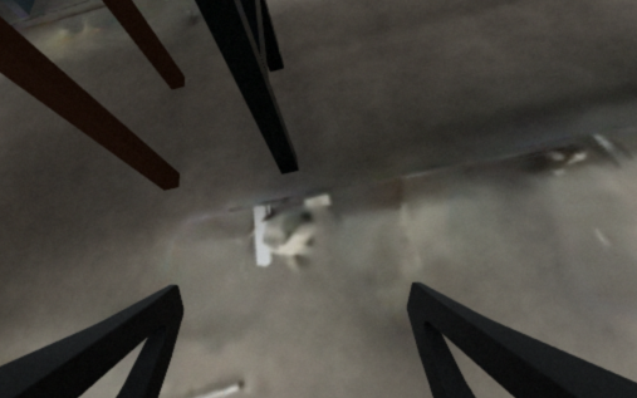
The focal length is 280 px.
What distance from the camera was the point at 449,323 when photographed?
83 millimetres

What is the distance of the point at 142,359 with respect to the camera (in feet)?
0.278

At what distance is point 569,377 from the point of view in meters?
0.053

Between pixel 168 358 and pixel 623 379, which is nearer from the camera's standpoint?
pixel 623 379

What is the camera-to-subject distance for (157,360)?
0.085 m

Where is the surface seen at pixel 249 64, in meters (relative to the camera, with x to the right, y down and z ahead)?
(-0.096, -0.177, 0.385)

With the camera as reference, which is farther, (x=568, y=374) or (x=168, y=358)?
(x=168, y=358)

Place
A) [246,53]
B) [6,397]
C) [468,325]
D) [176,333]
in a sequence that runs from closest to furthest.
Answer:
1. [6,397]
2. [468,325]
3. [176,333]
4. [246,53]

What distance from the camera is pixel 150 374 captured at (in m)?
0.082

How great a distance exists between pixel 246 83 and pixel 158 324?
0.386 metres

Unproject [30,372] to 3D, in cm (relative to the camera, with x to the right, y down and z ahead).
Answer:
(-5.5, 3.3, 4.9)

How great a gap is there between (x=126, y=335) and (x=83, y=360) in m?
0.014

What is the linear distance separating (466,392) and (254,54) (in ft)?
1.318

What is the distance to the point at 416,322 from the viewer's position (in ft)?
0.342

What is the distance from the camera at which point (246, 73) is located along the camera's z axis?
1.299ft

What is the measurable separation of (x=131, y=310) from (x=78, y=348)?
0.78 inches

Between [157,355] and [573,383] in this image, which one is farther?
[157,355]

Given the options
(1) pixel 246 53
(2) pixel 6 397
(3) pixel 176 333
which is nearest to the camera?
(2) pixel 6 397

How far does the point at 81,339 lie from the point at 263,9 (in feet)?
2.407

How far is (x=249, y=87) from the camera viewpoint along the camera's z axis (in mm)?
416

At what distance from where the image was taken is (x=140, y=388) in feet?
0.259

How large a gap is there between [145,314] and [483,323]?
0.095 m

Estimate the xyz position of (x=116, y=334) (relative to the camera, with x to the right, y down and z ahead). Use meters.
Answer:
(-0.052, 0.035, 0.067)
